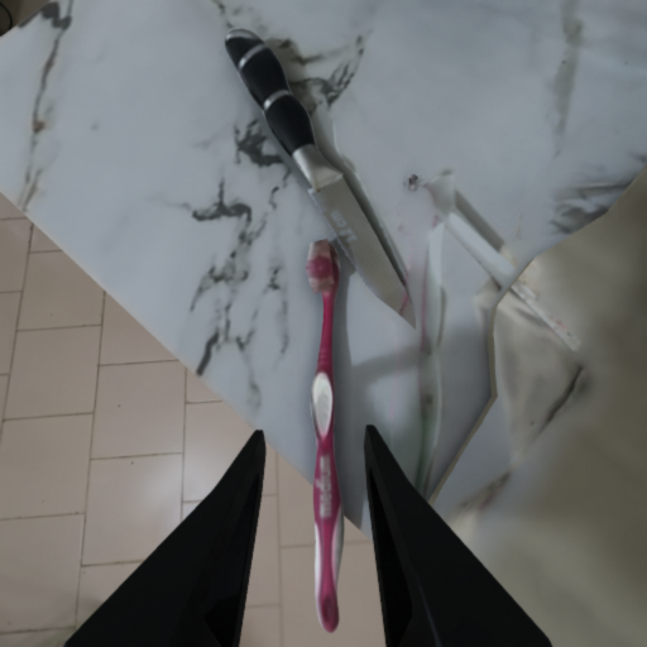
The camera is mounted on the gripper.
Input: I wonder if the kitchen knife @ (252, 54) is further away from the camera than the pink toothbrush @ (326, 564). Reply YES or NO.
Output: YES
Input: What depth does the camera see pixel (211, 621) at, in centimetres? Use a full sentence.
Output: The distance between the lens and pixel (211, 621) is 9.5 centimetres.
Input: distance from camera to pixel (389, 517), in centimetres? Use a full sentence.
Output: From the lens, pixel (389, 517) is about 8.6 centimetres away.
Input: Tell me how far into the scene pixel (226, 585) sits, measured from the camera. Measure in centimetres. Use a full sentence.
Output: The range from the camera to pixel (226, 585) is 9.9 centimetres.
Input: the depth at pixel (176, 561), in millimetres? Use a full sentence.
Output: The z-distance from the camera to pixel (176, 561) is 70 millimetres.
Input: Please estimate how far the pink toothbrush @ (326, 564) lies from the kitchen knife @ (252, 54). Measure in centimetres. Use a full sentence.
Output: As the crow flies, the pink toothbrush @ (326, 564) to the kitchen knife @ (252, 54) is 27.9 centimetres.
